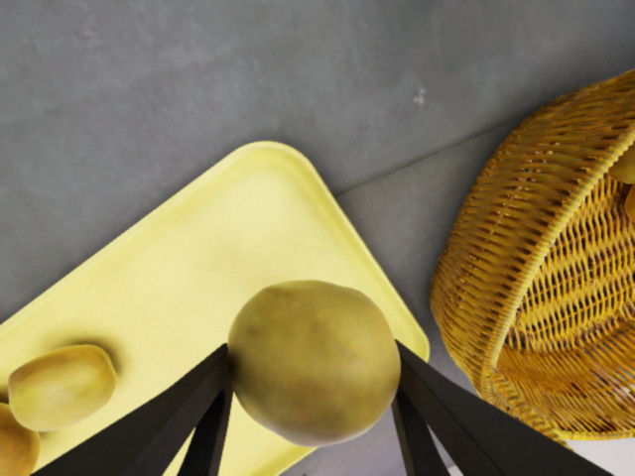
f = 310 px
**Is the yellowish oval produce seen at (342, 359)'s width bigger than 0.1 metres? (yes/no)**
no

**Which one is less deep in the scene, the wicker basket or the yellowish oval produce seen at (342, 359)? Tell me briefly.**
The yellowish oval produce sits closer.

